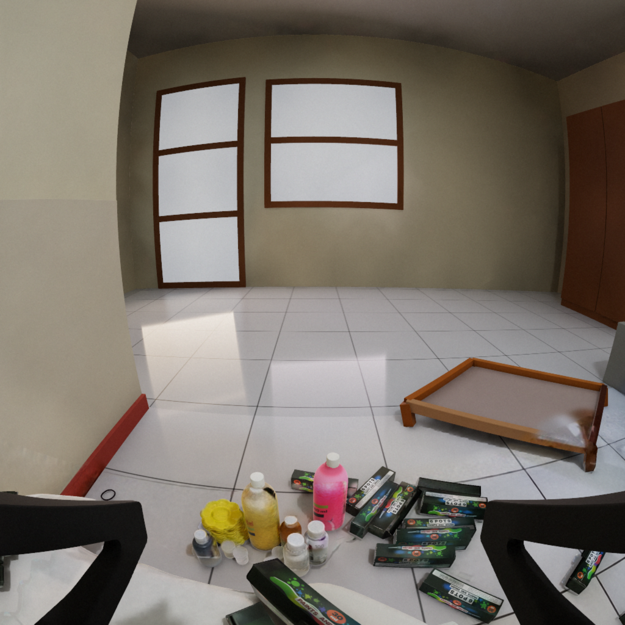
Q: Break down the path from the hand to the finished box at <292, 602> into its three gripper-frame parts.
A) 16 mm to the left, 148 mm up and 119 mm forward B) 16 mm to the left, 148 mm down and 119 mm forward
A: B) 16 mm to the left, 148 mm down and 119 mm forward
Q: how much do we shift the wrist sideways to center the fingers on the point at <409, 622>
A) 86 mm to the right B) 86 mm to the left
A: A) 86 mm to the right
Q: In the tool frame, where vertically is the point at <409, 622> compared with the gripper's line of pointing?
A) 205 mm down B) 205 mm up
A: A) 205 mm down
Q: Is the tool tip closer to the point at <288, 584> or the point at <185, 592>?
A) the point at <288, 584> B) the point at <185, 592>
A: A) the point at <288, 584>
Q: how far ahead of the gripper tips is the point at <409, 622> along its axis
A) 90 mm B) 135 mm C) 202 mm D) 60 mm
A: B) 135 mm
